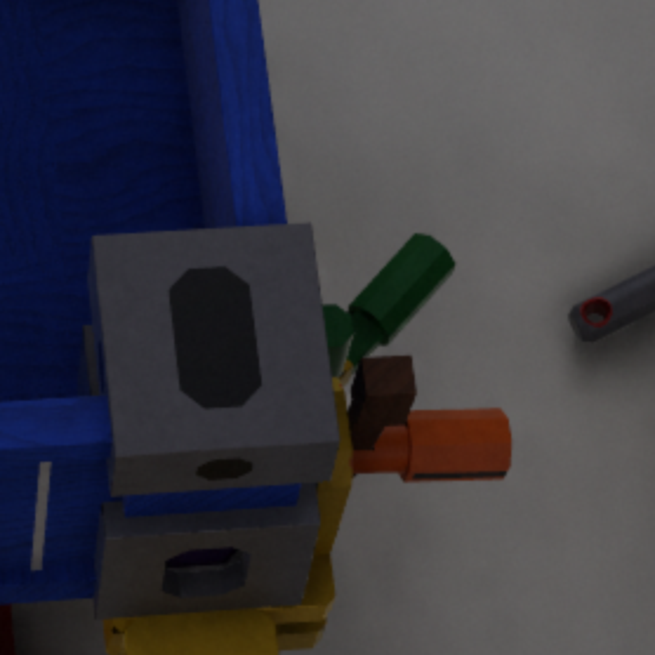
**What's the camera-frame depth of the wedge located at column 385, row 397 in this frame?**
1.12 m

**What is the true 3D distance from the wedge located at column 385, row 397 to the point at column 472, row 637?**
0.20 m

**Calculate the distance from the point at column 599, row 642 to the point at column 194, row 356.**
0.27 m

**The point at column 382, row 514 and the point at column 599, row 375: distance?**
0.09 m

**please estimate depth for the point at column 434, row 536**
1.32 m

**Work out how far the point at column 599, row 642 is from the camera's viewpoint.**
1.31 m

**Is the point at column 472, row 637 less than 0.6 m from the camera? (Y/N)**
N

